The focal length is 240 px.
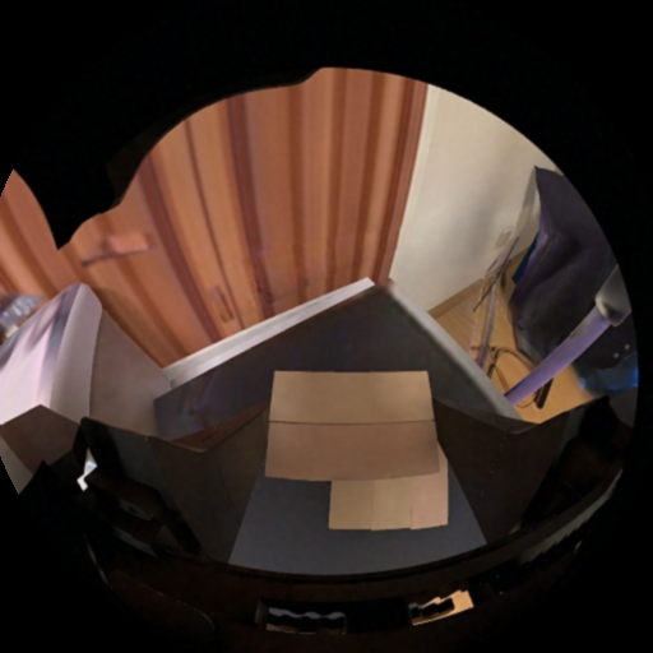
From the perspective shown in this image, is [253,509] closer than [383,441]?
No

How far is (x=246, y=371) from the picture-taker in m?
0.188

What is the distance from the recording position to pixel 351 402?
104 mm

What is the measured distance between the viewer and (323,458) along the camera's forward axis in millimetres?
90

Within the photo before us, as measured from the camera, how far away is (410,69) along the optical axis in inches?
0.35

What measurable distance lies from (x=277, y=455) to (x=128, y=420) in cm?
12.5

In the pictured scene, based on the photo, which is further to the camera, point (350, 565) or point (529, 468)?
point (350, 565)

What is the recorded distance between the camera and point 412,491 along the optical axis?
11.7 centimetres

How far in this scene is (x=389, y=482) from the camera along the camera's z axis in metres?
0.122

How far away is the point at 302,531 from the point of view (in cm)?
11.7

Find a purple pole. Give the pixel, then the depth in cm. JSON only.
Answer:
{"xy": [594, 328], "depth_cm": 17.0}

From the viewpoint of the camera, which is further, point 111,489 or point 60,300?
point 60,300

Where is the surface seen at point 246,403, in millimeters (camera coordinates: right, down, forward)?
(-61, 59, 172)

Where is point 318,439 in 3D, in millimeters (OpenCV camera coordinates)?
(-4, 48, 95)

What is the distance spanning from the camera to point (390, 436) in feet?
0.309

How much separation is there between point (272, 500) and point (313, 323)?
5.81 inches

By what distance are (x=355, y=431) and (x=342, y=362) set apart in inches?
3.74

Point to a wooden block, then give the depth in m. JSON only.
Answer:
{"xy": [328, 403], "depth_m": 0.104}
